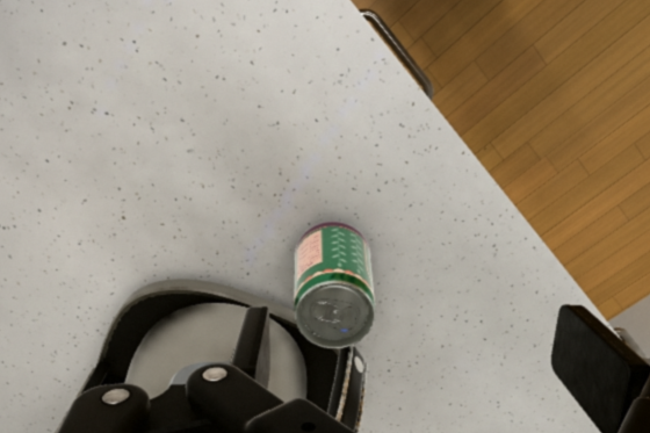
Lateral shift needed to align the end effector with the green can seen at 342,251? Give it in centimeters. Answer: 1.2 left
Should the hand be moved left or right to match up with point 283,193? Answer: left
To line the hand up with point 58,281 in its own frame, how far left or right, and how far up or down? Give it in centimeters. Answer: 23.5 left, then 8.6 down
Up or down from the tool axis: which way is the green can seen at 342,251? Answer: down
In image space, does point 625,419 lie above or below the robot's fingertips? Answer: Below.
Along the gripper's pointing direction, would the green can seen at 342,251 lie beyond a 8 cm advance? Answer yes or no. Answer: Yes.
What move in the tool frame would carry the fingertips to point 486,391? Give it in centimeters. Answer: 12.4 right, then 20.5 down, then 26.6 forward
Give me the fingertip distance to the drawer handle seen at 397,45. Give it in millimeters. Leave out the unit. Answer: 334
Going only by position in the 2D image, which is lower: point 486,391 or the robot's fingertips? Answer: Point 486,391.
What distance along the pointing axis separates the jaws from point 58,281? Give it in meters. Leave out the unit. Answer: 0.253
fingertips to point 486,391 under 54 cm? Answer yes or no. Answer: Yes.
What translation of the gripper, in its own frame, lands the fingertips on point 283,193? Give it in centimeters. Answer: 5.3 left, then 1.3 down, then 24.0 forward
